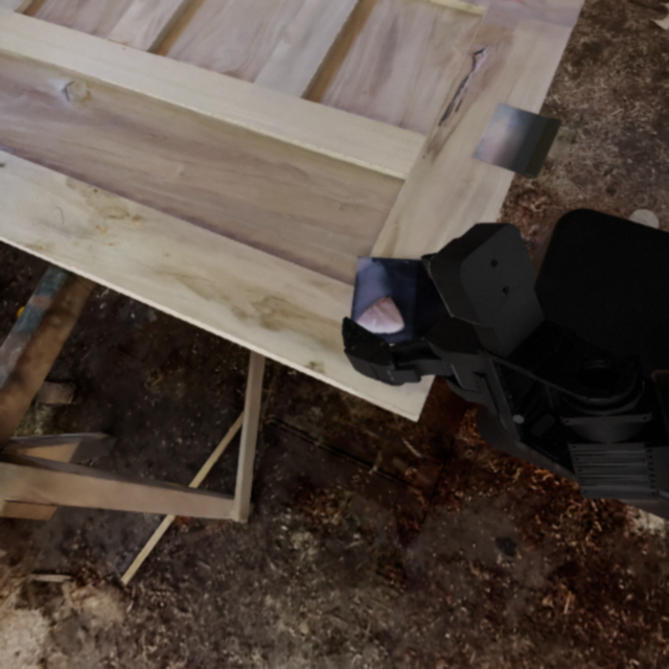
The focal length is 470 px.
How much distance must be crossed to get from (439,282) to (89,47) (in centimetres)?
87.2

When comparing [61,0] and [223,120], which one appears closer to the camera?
[223,120]

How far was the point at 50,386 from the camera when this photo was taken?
4.693 ft

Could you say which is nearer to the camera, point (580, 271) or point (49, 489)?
point (49, 489)

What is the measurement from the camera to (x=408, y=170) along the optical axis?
26.97 inches

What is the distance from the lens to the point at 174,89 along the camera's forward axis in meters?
0.774

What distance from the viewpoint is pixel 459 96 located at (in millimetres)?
719

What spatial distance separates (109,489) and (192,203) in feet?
1.757

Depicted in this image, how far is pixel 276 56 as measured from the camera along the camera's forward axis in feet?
2.548

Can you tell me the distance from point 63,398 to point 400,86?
1287mm

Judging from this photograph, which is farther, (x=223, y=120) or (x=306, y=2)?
(x=306, y=2)

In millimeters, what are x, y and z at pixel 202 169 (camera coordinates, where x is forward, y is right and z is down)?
(735, -207, -258)

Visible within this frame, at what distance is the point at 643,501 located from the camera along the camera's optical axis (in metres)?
0.987

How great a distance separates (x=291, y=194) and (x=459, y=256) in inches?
19.53

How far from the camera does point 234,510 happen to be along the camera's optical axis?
3.912 feet

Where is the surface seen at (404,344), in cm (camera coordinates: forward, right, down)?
(38.0, 5.6, 0.8)

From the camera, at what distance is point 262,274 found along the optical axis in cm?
65.2

